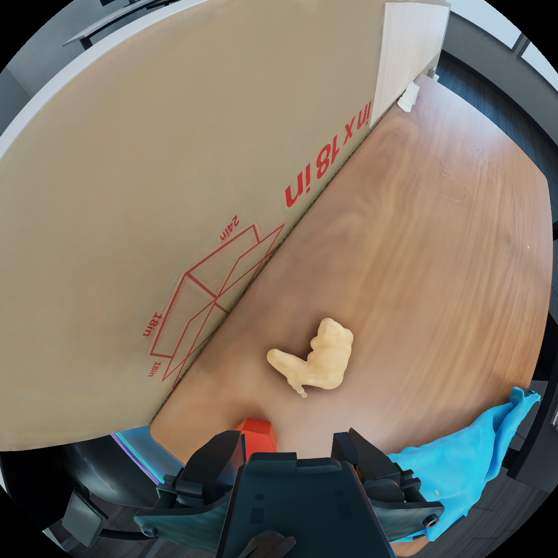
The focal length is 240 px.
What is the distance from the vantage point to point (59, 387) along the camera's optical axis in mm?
64

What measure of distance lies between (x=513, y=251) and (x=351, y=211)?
0.222m

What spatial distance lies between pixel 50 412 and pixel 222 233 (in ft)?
0.420

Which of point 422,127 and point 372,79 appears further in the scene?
point 422,127

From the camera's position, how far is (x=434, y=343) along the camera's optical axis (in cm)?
16.9

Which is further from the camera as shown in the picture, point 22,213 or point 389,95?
point 389,95

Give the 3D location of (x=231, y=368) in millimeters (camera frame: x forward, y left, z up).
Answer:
(168, 36, -67)

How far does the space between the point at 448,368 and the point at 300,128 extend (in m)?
0.219

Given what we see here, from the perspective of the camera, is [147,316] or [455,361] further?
[455,361]

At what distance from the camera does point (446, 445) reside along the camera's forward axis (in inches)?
4.74

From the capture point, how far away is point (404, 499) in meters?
0.047

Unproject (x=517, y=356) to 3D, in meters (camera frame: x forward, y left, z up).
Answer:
(0.159, -0.265, -0.086)

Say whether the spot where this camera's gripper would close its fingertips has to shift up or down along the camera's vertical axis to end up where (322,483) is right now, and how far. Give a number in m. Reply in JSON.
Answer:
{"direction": "up", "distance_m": 0.043}

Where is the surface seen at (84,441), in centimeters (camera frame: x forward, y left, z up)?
(35.4, 48.5, -40.6)

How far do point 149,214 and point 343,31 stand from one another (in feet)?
0.487

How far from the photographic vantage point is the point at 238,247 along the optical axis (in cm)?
14.1

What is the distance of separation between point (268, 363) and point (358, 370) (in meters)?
0.069

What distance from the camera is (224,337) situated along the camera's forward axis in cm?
17.4

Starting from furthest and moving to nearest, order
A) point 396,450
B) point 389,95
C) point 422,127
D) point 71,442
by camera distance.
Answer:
point 422,127 → point 389,95 → point 396,450 → point 71,442

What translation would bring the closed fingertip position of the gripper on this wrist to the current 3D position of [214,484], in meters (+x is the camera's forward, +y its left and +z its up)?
(-0.046, 0.025, 0.018)

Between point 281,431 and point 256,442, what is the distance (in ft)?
0.105

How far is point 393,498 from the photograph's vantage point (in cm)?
4.7

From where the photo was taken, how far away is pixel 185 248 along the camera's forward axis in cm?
10.1

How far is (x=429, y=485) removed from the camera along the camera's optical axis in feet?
0.352

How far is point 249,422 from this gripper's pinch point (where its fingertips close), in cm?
5.4

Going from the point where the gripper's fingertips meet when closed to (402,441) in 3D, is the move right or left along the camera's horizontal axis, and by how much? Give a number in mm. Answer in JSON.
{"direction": "right", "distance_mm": 100}

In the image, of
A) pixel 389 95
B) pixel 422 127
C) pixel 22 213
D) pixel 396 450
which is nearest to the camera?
pixel 22 213
